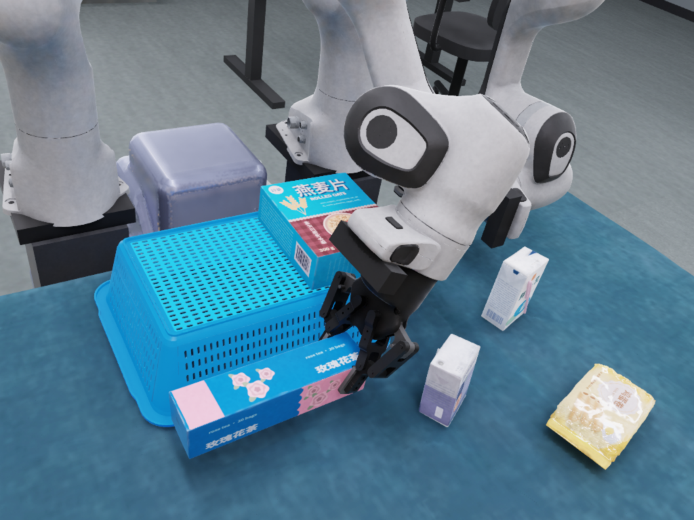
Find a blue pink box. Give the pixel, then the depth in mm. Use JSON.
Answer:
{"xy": [207, 412], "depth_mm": 605}

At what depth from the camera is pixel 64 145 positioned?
865mm

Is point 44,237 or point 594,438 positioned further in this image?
point 44,237

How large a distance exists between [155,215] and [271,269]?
0.408 m

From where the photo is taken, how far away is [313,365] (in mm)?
676

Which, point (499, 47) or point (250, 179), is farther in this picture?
point (250, 179)

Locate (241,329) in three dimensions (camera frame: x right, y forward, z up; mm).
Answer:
(-123, 718, -81)

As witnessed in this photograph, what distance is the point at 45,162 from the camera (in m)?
0.873

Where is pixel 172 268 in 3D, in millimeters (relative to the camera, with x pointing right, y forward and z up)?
(-217, 767, -11)

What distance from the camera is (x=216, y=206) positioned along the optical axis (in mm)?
1119

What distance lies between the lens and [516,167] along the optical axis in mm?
598

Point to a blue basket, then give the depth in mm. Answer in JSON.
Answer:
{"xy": [141, 361], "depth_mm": 738}

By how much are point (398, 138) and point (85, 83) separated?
19.34 inches

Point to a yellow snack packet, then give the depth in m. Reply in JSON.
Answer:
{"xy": [610, 397], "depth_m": 0.790}

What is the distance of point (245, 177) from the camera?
1.119 metres

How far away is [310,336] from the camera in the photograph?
0.783 m

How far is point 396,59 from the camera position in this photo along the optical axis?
70.6 cm

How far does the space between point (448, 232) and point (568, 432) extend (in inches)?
13.03

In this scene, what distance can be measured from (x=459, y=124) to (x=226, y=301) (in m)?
0.341

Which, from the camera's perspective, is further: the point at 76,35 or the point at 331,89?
the point at 331,89
